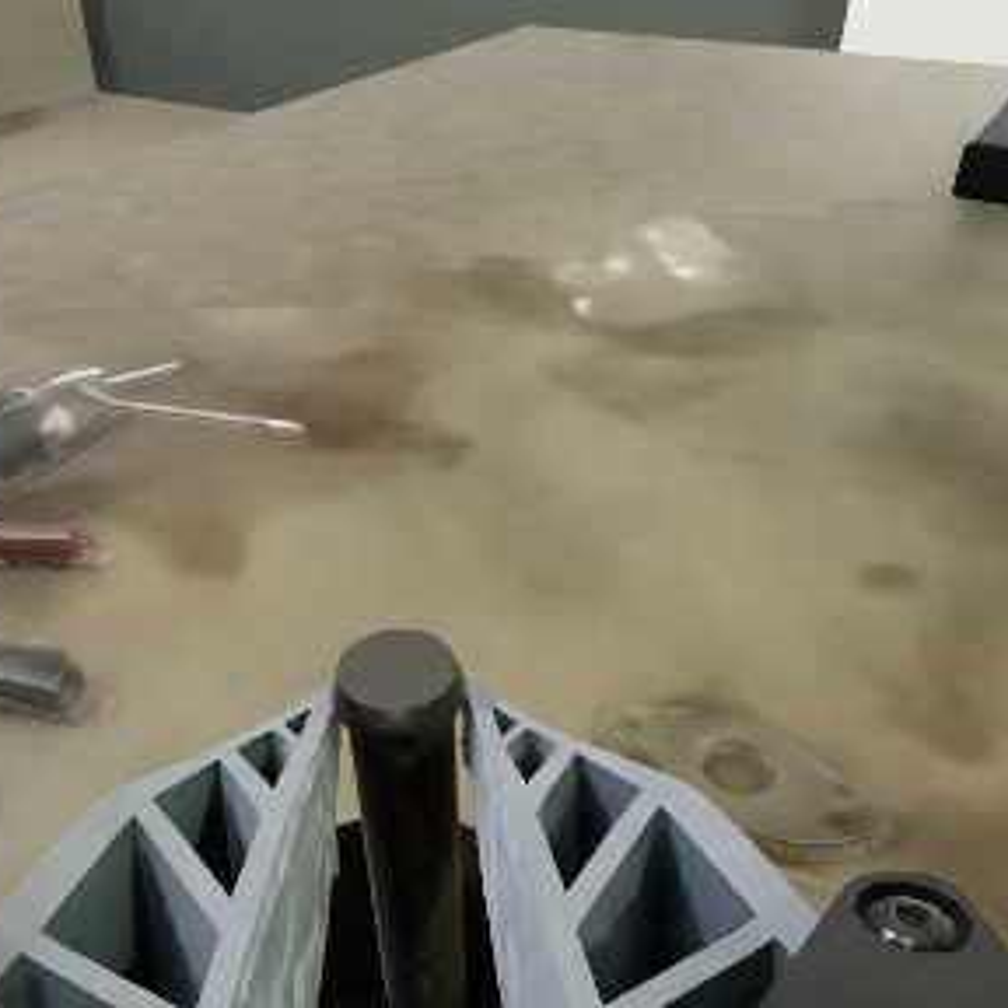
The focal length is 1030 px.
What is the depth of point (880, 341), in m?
0.563
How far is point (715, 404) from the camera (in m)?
0.510
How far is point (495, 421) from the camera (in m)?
0.502
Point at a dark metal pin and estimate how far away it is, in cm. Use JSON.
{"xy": [411, 715], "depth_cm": 10.4}
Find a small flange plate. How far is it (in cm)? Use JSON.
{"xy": [817, 824], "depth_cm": 29.4}
